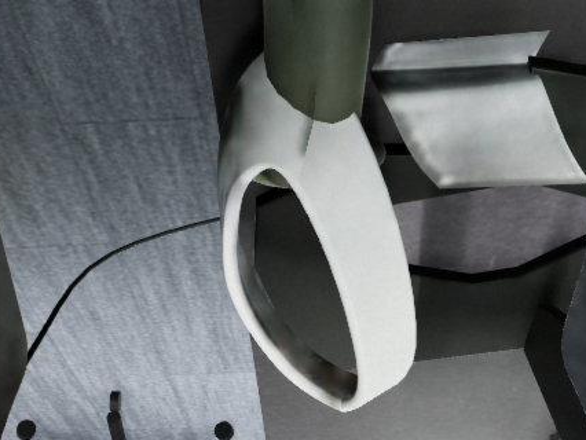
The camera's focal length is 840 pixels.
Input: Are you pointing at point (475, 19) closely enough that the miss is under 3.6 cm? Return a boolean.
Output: false
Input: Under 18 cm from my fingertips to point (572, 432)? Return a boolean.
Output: false
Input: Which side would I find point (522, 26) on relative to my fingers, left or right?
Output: right
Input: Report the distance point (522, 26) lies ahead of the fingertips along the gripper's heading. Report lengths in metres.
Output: 0.133 m
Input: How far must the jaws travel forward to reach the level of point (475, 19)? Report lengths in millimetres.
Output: 132 mm
